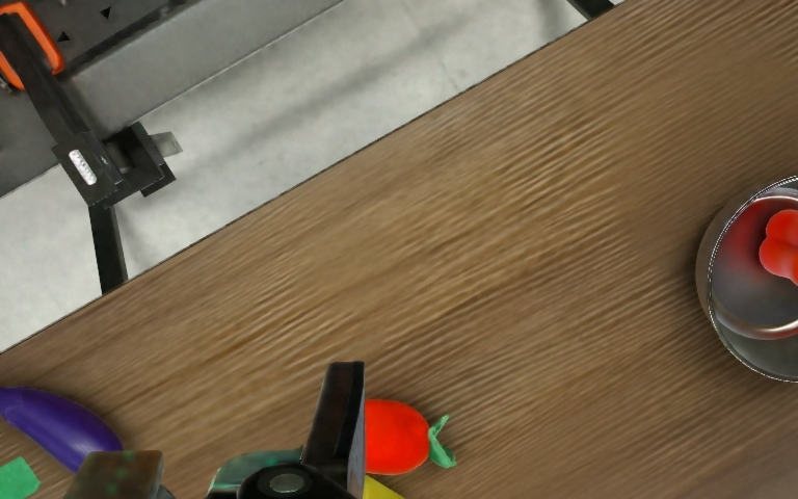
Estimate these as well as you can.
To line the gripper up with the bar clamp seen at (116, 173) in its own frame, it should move 19.3 centimetres to the left and 2.3 centimetres down.
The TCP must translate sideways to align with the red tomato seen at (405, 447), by 4.7 centimetres to the left.
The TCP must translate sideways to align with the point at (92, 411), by 23.1 centimetres to the left.
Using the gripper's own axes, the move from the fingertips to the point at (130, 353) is 20.8 centimetres to the left, 13.8 centimetres down and 32.0 centimetres forward.
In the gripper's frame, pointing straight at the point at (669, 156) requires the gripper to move down.
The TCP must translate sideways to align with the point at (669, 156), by 10.3 centimetres to the right.
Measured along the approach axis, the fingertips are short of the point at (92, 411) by 31.3 centimetres.
